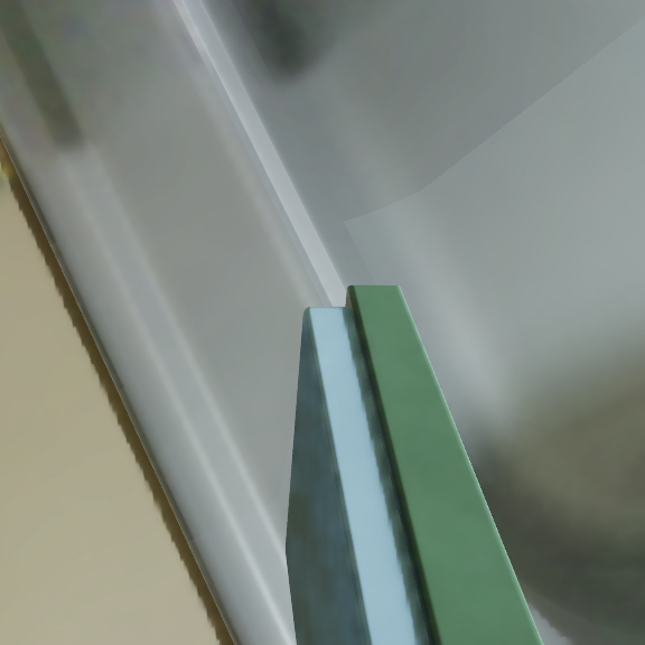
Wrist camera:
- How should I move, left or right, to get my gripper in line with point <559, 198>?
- right
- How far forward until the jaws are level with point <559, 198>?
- approx. 207 millimeters
